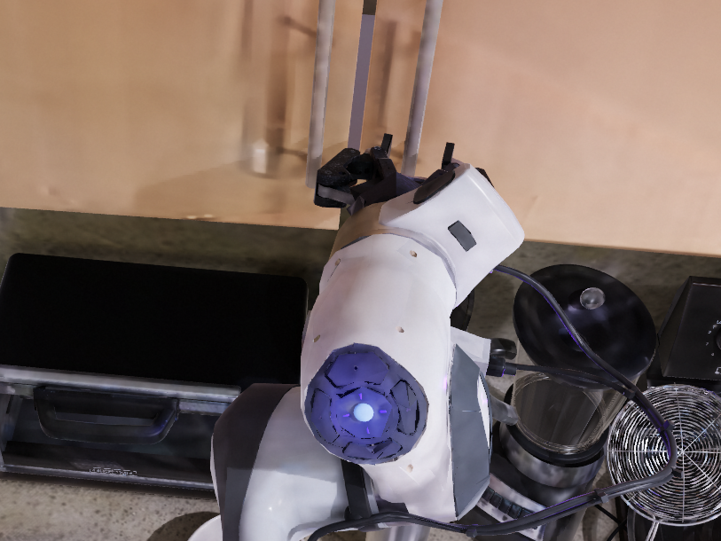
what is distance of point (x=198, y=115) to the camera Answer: Looks like 96.1 centimeters.
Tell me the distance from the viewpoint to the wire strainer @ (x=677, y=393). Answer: Somewhere near 130.6 centimeters.
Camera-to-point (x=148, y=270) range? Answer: Depth: 149.8 centimeters.
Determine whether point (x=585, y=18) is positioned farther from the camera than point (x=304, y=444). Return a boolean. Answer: True
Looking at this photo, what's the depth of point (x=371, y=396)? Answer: Estimated at 64.6 centimeters.
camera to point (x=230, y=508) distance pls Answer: Estimated at 72.1 centimeters.
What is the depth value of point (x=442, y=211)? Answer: It's roughly 74.6 centimeters from the lens.
